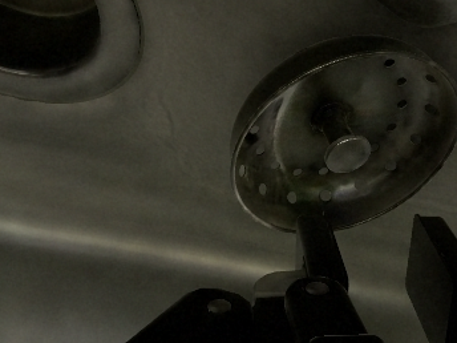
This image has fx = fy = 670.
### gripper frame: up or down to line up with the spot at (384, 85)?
up

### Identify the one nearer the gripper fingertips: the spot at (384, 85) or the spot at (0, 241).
spot at (384, 85)

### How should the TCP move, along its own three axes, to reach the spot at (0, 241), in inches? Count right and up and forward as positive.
(-6.1, -2.6, 5.8)

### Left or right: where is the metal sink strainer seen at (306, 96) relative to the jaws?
left

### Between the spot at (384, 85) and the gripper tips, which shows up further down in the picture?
the gripper tips

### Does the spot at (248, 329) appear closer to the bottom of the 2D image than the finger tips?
yes

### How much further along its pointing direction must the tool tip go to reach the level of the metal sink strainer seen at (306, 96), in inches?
2.5

